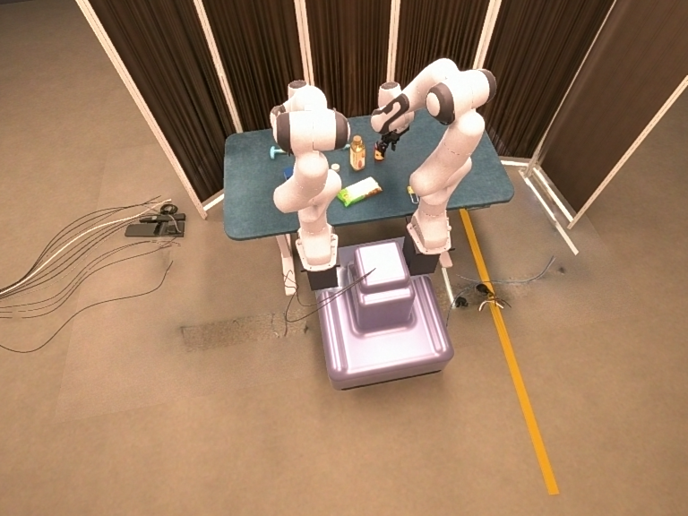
<question>Distance between pixel (245, 64) and the drink bottle at (359, 145) please
Use a full sentence.</question>
<answer>The drink bottle at (359, 145) lies at a distance from pixel (245, 64) of about 0.92m.</answer>
<question>How far off is pixel (341, 333) from whoever took this picture? Use a full sentence.</question>
<answer>As far as I can tell, pixel (341, 333) is 1.85m from the camera.</answer>
<question>Camera-to-drink bottle at (359, 145) range? Use a full sentence.</question>
<answer>The distance between the lens and the drink bottle at (359, 145) is 1.79m.</answer>
<question>Of pixel (245, 64) and pixel (382, 305), which sits deeper in the scene? Use a full sentence.</question>
<answer>Comparing pixel (245, 64) with pixel (382, 305), the object at greater depth is pixel (245, 64).</answer>
<question>Give me the depth of pixel (386, 334). Tell me briefly.</question>
<answer>The z-distance from the camera to pixel (386, 334) is 1.84m.</answer>
